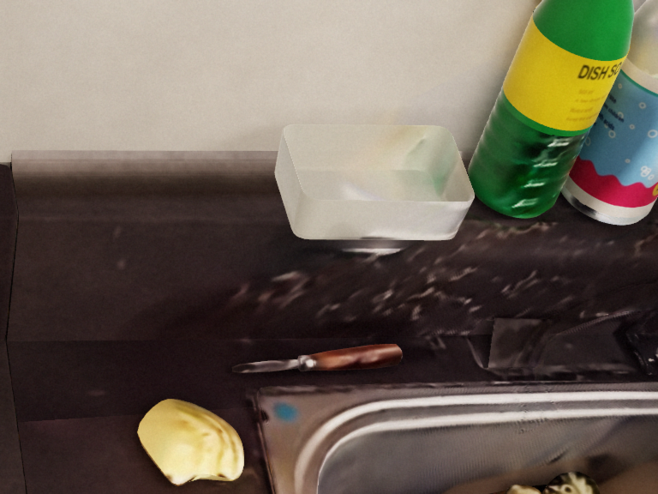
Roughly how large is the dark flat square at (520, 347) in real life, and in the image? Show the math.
Real size: about 4.8 cm
Opposite edges: (520, 318), (520, 368)
Size in the image = 368 - 318 = 50 px
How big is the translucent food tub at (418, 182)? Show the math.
Real size: about 16.6 cm
Opposite edges: (276, 182), (470, 182)
Size in the image = 470 - 276 = 194 px
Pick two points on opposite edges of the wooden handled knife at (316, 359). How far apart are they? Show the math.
Real size: about 15.6 cm
Opposite edges: (235, 365), (402, 354)
Size in the image = sqrt((402 - 235)^2 + (365 - 354)^2) = 167 px
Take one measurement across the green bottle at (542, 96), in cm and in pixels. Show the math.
Real size: about 8.4 cm
Opposite edges: (504, 80), (596, 119)
Size in the image = sqrt((596 - 504)^2 + (119 - 80)^2) = 100 px
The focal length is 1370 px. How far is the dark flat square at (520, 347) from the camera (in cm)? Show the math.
Depth = focal length * real size / size in the image = 1370 * 4.8 / 50 = 131.5 cm
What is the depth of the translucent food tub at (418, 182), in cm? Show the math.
Depth = focal length * real size / size in the image = 1370 * 16.6 / 194 = 117.2 cm
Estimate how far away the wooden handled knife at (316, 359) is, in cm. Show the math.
Depth = focal length * real size / size in the image = 1370 * 15.6 / 167 = 128.0 cm
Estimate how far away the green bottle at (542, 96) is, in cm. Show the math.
Depth = focal length * real size / size in the image = 1370 * 8.4 / 100 = 115.1 cm
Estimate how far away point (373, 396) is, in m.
1.24
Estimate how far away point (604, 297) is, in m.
1.33
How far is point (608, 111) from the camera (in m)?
1.19
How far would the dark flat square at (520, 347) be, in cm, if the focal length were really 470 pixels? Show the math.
Depth = focal length * real size / size in the image = 470 * 4.8 / 50 = 45.1 cm
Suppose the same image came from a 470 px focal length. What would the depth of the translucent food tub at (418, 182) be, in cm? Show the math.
Depth = focal length * real size / size in the image = 470 * 16.6 / 194 = 40.2 cm
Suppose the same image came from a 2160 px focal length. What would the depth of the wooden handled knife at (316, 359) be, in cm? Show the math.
Depth = focal length * real size / size in the image = 2160 * 15.6 / 167 = 201.8 cm
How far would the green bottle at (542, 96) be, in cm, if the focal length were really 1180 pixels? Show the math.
Depth = focal length * real size / size in the image = 1180 * 8.4 / 100 = 99.1 cm
